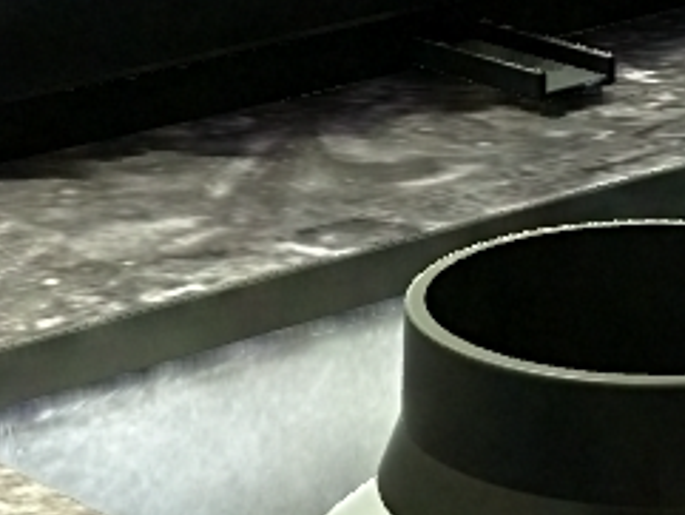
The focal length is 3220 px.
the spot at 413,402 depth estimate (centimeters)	62.0
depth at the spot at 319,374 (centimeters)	72.0
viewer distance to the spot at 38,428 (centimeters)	67.5
